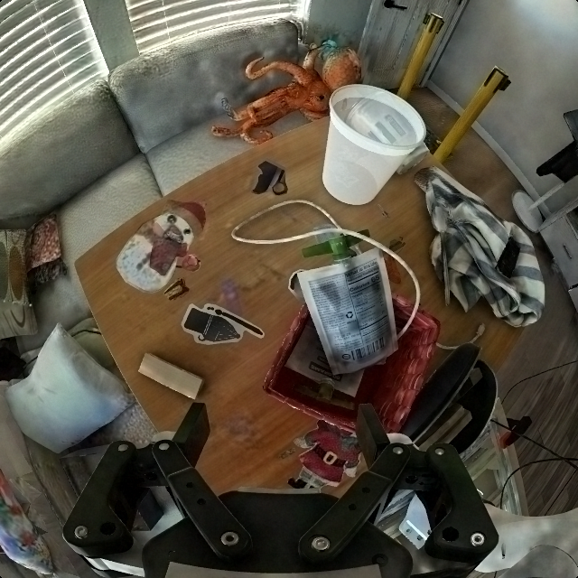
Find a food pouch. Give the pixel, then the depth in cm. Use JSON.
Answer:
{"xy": [342, 327], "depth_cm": 24.3}

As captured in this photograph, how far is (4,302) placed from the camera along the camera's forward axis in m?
0.65

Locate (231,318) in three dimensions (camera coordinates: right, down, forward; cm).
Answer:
(-6.7, 3.4, 32.1)

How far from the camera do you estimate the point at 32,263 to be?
0.78 meters

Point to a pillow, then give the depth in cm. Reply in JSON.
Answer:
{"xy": [82, 386], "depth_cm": 65.1}

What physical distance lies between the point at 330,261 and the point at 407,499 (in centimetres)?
51.4

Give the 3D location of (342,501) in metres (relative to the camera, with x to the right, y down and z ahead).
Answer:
(0.018, 0.069, 0.072)

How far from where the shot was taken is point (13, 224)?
2.549 ft

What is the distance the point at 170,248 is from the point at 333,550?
1.161 ft

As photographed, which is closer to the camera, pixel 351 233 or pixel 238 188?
pixel 351 233

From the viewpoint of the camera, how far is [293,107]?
1.03m

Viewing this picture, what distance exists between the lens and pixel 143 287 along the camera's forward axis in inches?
12.69

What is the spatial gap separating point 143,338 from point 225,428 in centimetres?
14.5

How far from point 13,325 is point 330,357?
1.11 meters

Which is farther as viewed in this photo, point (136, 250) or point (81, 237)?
point (81, 237)

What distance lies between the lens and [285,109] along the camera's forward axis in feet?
3.35

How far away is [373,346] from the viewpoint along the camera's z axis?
0.25 metres

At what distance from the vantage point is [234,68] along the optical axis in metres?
0.94

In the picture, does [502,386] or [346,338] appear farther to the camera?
[502,386]

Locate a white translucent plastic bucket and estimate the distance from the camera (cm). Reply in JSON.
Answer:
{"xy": [373, 133], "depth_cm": 34.1}
